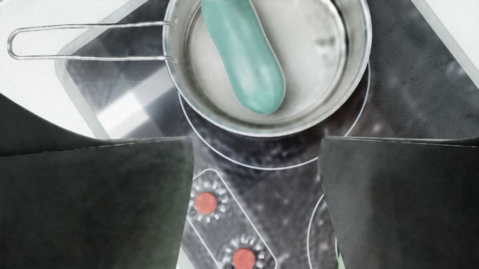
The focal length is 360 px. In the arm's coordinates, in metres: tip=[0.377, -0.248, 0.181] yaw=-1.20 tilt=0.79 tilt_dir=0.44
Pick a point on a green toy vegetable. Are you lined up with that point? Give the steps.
Green toy vegetable: at (266, 84)
Spot straight below the gripper: (260, 150)
Error right in the picture ≈ 0.003 m
Error up in the picture ≈ 0.031 m
Picture right, in the arm's axes = (cos(yaw), sin(yaw)) = (cos(-1.20), sin(-1.20)) = (0.362, -0.932)
Picture up, in the arm's axes = (-sin(yaw), cos(yaw)) = (0.932, 0.362)
Move = error right * picture right + error up * picture up = 0.003 * (0.362, -0.932) + 0.031 * (0.932, 0.362) = (0.030, 0.008) m
Target = tip + move = (0.377, -0.248) + (0.030, 0.008) = (0.407, -0.240) m
Distance to move = sqrt(0.030^2 + 0.008^2) = 0.031 m
Lined up (within 0.02 m)? 0.031 >= 0.02, so no
